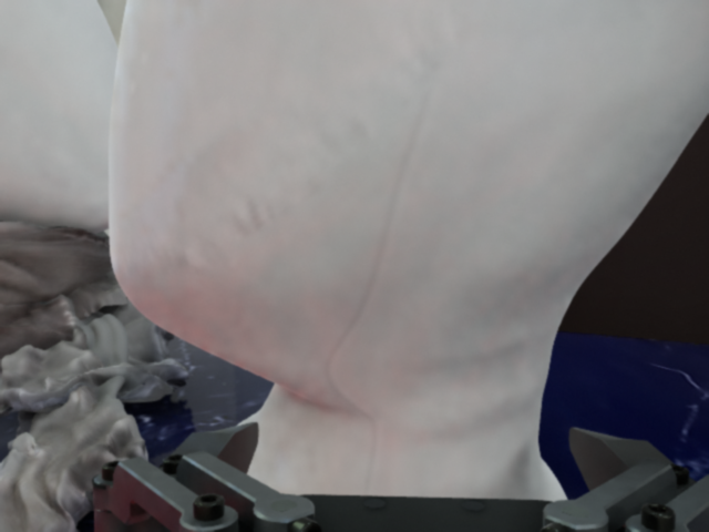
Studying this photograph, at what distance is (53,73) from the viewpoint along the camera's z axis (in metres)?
0.368

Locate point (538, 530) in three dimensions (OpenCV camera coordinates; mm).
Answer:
(35, 49, 126)

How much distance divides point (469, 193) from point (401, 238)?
0.069 feet

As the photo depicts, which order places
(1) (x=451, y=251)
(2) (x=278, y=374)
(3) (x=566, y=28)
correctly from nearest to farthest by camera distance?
(3) (x=566, y=28) → (1) (x=451, y=251) → (2) (x=278, y=374)

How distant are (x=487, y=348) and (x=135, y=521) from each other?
0.114m

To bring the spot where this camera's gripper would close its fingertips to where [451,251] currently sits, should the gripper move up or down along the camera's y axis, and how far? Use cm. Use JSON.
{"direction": "up", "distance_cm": 5.7}

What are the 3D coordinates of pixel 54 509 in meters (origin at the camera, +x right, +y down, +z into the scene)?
(-0.124, 0.101, 0.279)

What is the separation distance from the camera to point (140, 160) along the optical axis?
19.8 centimetres

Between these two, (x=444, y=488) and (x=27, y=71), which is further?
(x=27, y=71)

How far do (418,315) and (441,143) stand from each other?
54 millimetres

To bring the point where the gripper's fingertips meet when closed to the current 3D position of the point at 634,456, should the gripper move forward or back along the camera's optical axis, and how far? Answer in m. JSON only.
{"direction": "back", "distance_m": 0.062}

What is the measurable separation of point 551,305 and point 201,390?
260 millimetres

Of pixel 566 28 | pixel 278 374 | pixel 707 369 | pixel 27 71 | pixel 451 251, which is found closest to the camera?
pixel 566 28

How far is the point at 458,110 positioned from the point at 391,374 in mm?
87

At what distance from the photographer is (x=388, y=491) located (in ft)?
0.725

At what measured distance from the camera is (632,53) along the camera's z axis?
16.1cm

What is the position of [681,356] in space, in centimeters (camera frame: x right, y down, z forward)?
(21.8, 6.0, 44.9)

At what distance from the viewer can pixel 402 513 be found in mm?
133

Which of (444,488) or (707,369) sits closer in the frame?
(444,488)

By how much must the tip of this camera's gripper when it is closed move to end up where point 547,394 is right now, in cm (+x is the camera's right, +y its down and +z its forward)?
(9.6, 2.3, 16.8)

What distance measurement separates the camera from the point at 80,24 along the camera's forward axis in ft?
1.258

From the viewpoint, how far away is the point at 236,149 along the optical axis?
17.5cm

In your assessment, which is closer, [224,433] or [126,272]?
[224,433]

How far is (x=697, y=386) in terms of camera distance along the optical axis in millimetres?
407

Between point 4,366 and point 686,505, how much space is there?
33.0 cm

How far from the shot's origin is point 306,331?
202mm

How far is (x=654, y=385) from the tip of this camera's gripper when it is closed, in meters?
0.241
